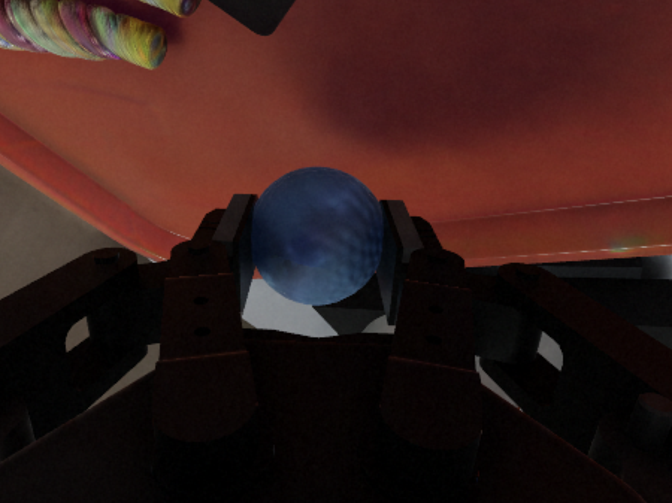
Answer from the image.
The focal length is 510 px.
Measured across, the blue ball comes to 4 cm.
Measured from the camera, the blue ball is 13 cm away.
